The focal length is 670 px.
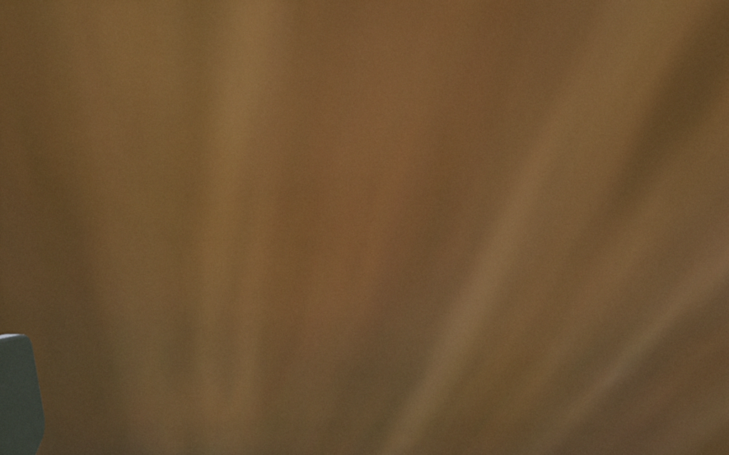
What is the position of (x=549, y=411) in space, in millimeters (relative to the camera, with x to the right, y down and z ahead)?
(141, 140, 506)

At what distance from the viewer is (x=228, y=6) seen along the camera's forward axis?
0.227 m

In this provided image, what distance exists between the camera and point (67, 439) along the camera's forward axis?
0.490 m

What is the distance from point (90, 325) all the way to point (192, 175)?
5.58 inches

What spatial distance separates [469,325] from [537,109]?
0.168m

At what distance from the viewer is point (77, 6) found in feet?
0.736

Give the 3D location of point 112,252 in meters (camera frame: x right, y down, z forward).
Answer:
(-0.124, 0.012, 0.326)

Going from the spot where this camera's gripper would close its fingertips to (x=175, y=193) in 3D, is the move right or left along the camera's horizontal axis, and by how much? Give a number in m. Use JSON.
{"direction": "left", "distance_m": 0.092}

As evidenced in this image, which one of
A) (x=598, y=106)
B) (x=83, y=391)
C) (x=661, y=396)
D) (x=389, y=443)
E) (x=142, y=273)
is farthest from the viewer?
(x=389, y=443)

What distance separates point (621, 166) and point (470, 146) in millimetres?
73

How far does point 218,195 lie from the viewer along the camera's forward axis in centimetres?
30.0

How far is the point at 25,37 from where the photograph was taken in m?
0.232

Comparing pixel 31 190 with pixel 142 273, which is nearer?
pixel 31 190

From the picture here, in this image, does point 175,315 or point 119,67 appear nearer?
point 119,67

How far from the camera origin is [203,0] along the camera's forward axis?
0.739ft

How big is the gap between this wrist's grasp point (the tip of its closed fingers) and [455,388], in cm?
39.6

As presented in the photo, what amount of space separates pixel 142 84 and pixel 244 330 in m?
0.181

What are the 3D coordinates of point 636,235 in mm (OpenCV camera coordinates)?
(140, 4, 342)

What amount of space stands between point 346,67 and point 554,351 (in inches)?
10.44

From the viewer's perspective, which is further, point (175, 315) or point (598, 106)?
point (175, 315)

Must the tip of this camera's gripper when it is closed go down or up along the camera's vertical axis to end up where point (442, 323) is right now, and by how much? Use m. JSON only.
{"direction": "down", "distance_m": 0.038}

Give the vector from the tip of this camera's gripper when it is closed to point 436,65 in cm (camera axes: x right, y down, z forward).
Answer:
(1.9, -8.1, 16.7)

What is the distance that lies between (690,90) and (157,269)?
25.9cm

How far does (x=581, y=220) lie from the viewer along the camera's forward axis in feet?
1.082

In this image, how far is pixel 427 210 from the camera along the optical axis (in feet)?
1.038

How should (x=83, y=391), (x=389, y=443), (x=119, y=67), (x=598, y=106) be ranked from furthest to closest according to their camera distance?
(x=389, y=443) → (x=83, y=391) → (x=598, y=106) → (x=119, y=67)

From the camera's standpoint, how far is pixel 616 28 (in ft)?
0.801
